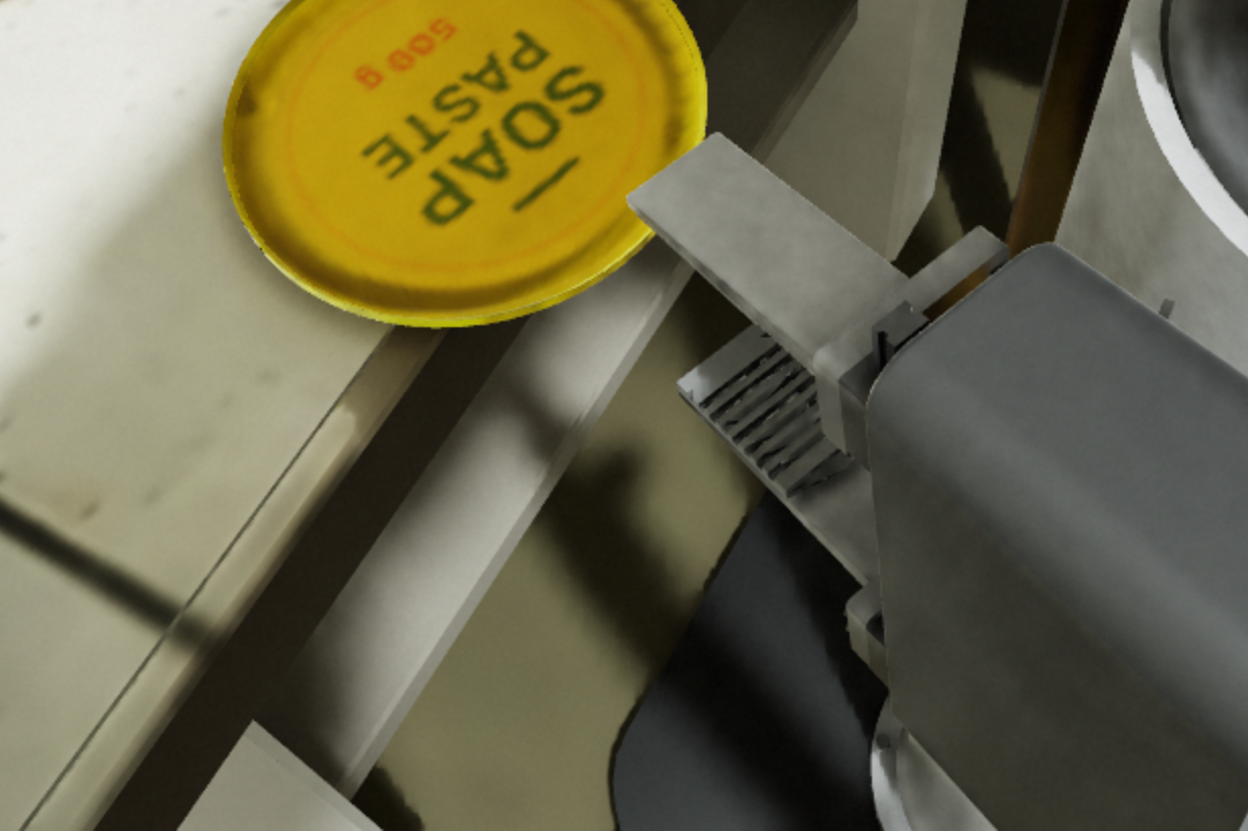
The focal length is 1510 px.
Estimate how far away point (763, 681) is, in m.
1.083
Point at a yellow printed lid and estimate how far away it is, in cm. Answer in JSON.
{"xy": [576, 78], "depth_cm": 39.7}
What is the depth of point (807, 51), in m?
1.015
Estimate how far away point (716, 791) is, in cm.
104.6
